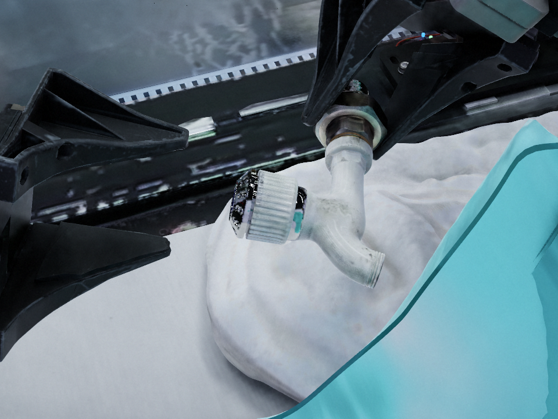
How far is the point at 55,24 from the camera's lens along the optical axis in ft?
3.323

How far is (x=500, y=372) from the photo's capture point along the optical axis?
30.2 centimetres

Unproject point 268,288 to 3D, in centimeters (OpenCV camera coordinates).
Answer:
(-0.7, 5.1, 70.4)

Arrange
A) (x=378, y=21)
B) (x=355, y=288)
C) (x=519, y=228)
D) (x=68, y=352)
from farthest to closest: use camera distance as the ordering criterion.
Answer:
(x=68, y=352)
(x=355, y=288)
(x=378, y=21)
(x=519, y=228)

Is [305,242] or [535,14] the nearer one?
[535,14]

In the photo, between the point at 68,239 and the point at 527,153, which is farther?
the point at 68,239

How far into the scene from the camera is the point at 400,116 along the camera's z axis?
25.10 inches

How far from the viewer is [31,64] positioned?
0.971 metres

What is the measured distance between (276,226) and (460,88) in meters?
0.136

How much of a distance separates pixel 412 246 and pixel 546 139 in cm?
42.3

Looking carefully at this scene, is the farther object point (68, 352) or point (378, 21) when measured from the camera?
point (68, 352)

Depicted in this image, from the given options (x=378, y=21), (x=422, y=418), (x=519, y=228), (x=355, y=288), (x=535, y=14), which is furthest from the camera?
(x=355, y=288)

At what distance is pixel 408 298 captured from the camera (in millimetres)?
318

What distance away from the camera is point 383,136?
0.641m

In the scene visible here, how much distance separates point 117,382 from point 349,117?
250mm

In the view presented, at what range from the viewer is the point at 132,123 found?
0.572 m

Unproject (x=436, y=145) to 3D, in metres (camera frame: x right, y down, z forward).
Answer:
(0.124, -0.051, 0.852)

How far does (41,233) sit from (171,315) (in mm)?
189

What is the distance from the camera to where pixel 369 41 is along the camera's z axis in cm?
59.1

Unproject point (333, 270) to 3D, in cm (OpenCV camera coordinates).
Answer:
(3.5, 3.9, 68.6)

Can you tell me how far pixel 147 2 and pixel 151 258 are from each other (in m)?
0.493

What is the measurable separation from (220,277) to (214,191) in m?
0.148

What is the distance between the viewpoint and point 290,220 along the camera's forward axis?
0.569m
